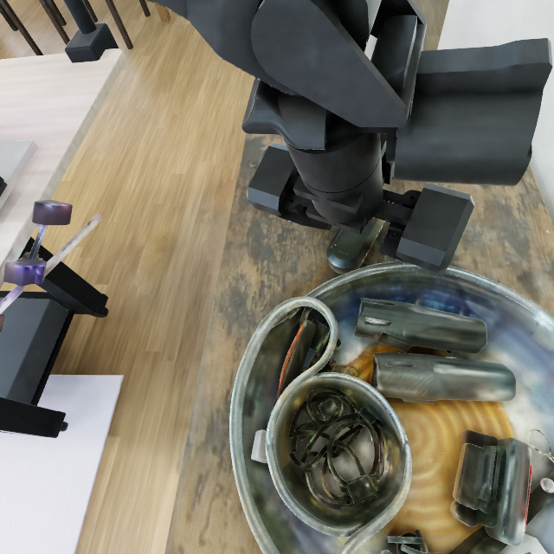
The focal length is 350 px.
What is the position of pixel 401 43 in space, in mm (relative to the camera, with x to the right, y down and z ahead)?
(57, -108, 163)

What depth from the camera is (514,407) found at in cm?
28.0

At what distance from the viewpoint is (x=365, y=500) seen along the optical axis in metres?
0.25

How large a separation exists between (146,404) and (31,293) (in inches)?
23.08

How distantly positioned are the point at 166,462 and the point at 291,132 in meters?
1.07

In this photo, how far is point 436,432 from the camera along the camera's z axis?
27.8 centimetres

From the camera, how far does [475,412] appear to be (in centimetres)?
28.2

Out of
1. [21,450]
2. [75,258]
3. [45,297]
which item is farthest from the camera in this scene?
[75,258]

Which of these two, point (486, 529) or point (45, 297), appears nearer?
point (486, 529)

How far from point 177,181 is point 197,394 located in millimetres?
1410

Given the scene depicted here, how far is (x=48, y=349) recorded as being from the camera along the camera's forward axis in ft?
3.53

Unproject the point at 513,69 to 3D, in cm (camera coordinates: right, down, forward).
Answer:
(10.1, -8.8, 15.0)

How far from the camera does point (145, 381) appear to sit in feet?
3.74

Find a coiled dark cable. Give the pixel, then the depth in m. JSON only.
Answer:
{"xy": [363, 491], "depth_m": 0.249}

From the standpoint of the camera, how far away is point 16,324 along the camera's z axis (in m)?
1.06

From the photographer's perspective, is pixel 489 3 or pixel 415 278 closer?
pixel 415 278

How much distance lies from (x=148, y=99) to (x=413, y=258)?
81.83 inches

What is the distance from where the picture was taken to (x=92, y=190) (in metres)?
1.63
